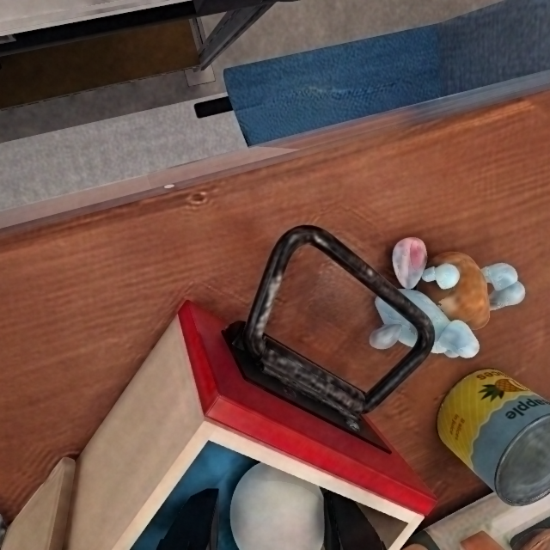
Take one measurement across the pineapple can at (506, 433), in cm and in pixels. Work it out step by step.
Actual size: about 6.1 cm
Opposite edges: (471, 470), (542, 397)
Size in pixels = sqrt((542 - 471)^2 + (470 - 397)^2) = 102 px
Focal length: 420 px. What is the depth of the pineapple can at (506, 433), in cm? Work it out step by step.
Depth = focal length * actual size / size in pixels = 420 * 6.1 / 102 = 25.1 cm
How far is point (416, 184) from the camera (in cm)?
22.2
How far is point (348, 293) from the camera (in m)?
0.229
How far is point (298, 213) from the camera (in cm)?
20.6
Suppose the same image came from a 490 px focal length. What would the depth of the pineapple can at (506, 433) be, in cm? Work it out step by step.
Depth = focal length * actual size / size in pixels = 490 * 6.1 / 102 = 29.3 cm
